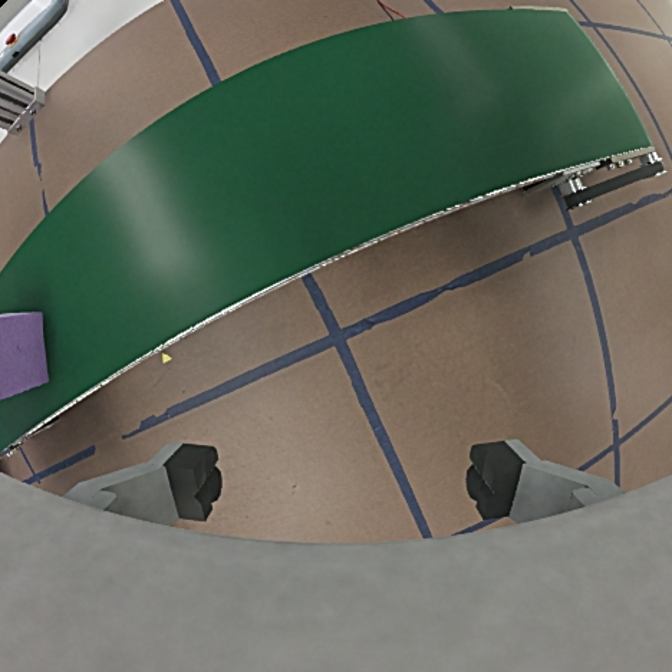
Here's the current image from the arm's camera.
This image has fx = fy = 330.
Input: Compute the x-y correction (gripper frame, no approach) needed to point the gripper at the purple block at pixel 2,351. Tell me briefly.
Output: It's 25.0 centimeters left and 2.2 centimeters up.
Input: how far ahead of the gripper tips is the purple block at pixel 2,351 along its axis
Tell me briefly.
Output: Something like 6.1 centimeters.
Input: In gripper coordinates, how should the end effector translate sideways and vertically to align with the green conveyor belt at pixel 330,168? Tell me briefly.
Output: Go 0.7 centimeters left and 12.4 centimeters up.
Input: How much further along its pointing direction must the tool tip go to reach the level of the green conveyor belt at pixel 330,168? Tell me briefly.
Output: Approximately 10.3 centimeters.
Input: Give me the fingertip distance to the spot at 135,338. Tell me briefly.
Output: My estimate: 17.6 centimeters.
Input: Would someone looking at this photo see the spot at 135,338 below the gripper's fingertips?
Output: No.
